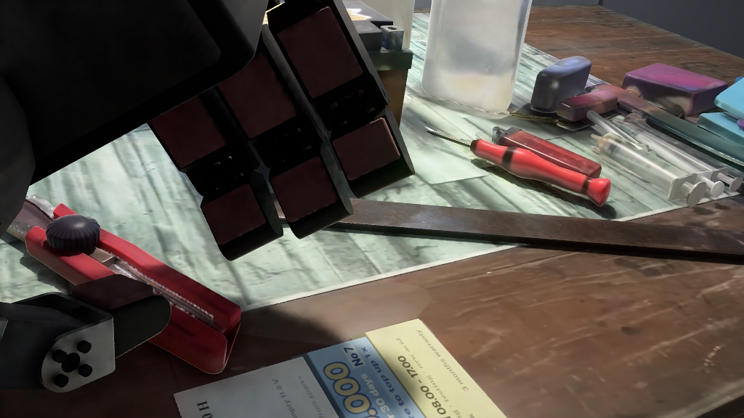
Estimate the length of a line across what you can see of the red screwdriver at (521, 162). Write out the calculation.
Physical size: about 13.1 cm
Edge pixels: (428, 130), (609, 194)
Size in the image = sqrt((609 - 428)^2 + (194 - 130)^2) = 192 px
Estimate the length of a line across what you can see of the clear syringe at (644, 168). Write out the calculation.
Physical size: about 8.1 cm
Edge pixels: (597, 145), (702, 197)
Size in the image = sqrt((702 - 597)^2 + (197 - 145)^2) = 117 px
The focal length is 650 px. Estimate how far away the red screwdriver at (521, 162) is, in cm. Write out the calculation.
Depth = focal length * physical size / size in the image = 650 * 13.1 / 192 = 44.3 cm
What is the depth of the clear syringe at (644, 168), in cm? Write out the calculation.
Depth = focal length * physical size / size in the image = 650 * 8.1 / 117 = 45.0 cm
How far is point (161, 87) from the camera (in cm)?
9.4
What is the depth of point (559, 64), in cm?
56.9
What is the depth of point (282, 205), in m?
0.275
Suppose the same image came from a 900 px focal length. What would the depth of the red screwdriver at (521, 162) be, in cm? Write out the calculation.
Depth = focal length * physical size / size in the image = 900 * 13.1 / 192 = 61.4 cm
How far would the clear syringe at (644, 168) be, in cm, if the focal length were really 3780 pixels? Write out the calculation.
Depth = focal length * physical size / size in the image = 3780 * 8.1 / 117 = 261.7 cm
